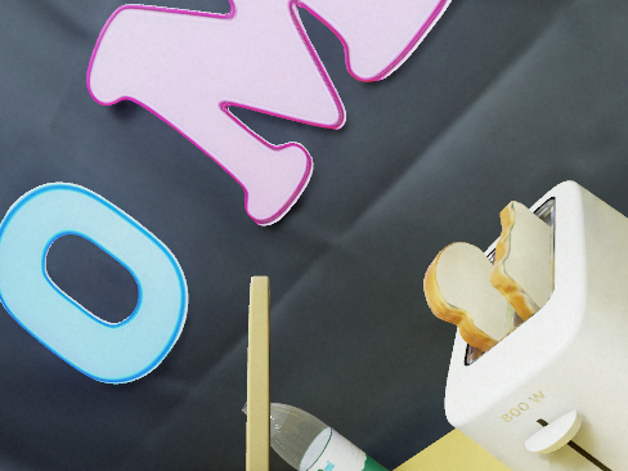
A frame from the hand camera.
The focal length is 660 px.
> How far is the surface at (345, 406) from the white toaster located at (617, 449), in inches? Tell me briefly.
It's about 22.9 inches.
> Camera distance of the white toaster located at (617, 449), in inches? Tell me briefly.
The white toaster located at (617, 449) sits about 15.9 inches away.
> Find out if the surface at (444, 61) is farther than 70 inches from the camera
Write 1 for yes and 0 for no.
0
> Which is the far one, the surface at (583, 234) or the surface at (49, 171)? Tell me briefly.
The more distant is the surface at (49, 171).
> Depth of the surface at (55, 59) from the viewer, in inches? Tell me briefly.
I'd estimate 31.3 inches.
